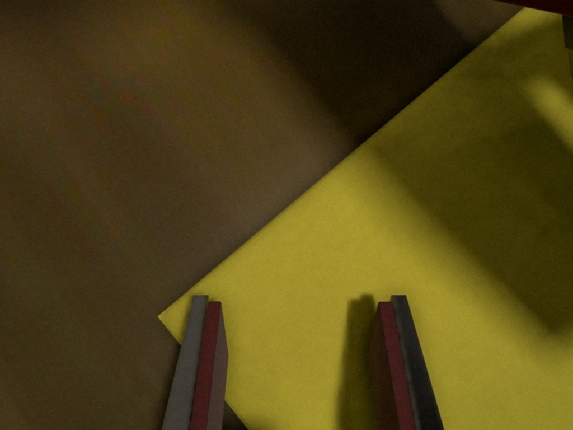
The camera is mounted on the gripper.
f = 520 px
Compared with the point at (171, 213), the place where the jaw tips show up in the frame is lower.
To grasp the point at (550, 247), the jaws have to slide right.
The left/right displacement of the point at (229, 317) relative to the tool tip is 19 mm to the left.
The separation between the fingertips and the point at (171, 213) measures 52 mm.
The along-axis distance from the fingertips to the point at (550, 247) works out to 26 mm.
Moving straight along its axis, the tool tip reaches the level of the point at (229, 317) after 10 mm.
